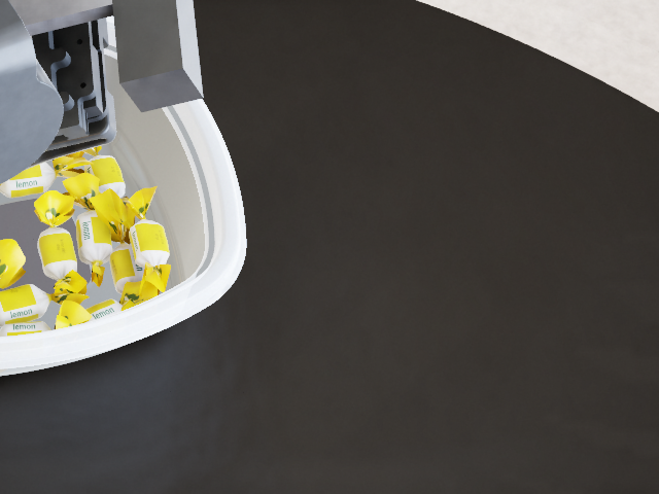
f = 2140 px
1. How far does the yellow wrapped candy at 58,211 lie from the point of view of this shot (cm)? Tell me briefly.
Looking through the camera, the yellow wrapped candy at 58,211 is about 94.9cm away.
2. How far does the point at 335,208 lie from the point of view of this shot (cm)? Tell me briefly.
Looking through the camera, the point at 335,208 is about 98.8cm away.
3. How far does the point at 9,138 lie from the point of view of this shot (cm)? Tell me briefly.
Looking through the camera, the point at 9,138 is about 75.1cm away.
4. How far does the point at 566,306 lie from the point of view of this shot (cm)? Tell me briefly.
Looking through the camera, the point at 566,306 is about 97.3cm away.
